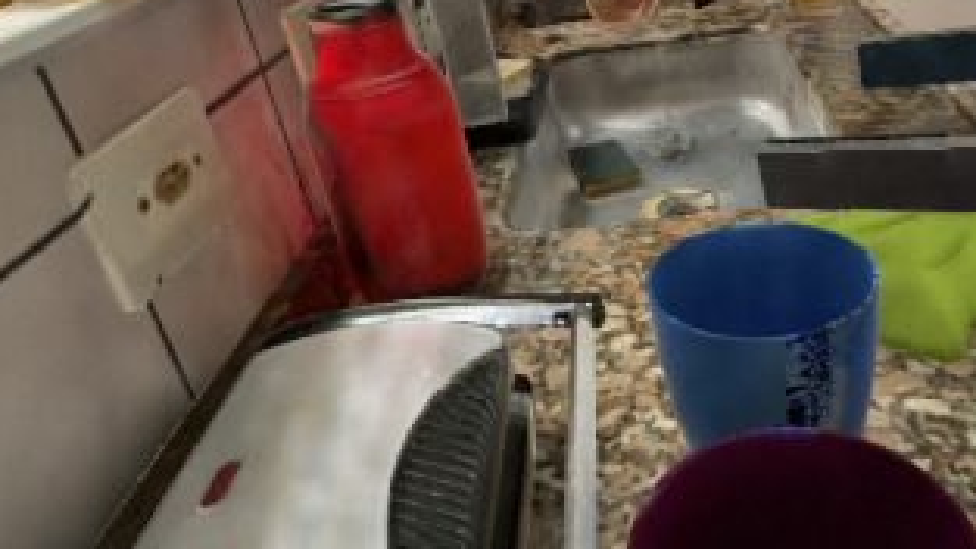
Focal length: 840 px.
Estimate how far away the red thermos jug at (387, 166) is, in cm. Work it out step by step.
Real size ≈ 9.9 cm
Edges: (321, 182), (467, 147)
Apparent size = sqrt((467 - 321)^2 + (182 - 147)^2) = 150 px
Depth = focal length * real size / apparent size = 840 * 9.9 / 150 = 55.4 cm
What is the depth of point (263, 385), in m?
0.418
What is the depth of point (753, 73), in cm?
118.5
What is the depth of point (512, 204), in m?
0.811
